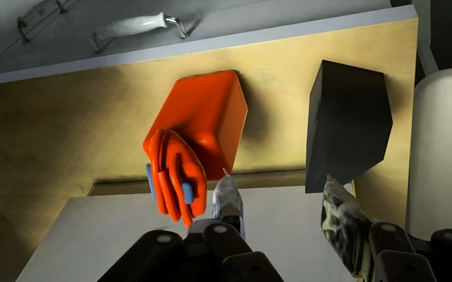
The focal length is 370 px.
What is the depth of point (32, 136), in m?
0.517
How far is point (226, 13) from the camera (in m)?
0.481
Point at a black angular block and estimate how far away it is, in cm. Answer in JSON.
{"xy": [352, 103], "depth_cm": 30.4}
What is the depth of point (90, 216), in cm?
47.3
